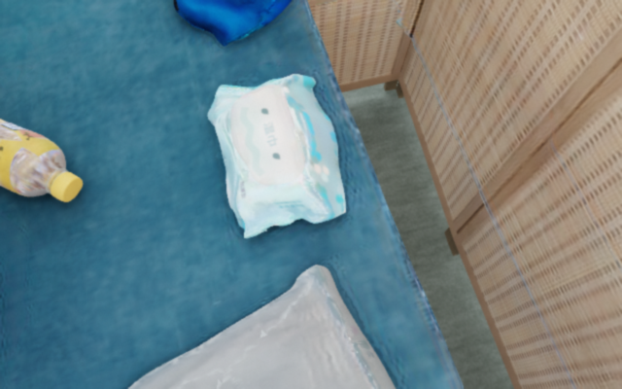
How far away from the viewer does the wet wipes pack at column 276, row 167 sit? A rough figure will do.
55 centimetres

Could you estimate how far the spot at column 250, row 342 is from the camera? A rough figure will do.
51 centimetres

Is it the spot at column 39, row 310 or the spot at column 566, row 278 that's closer to the camera?
the spot at column 39, row 310

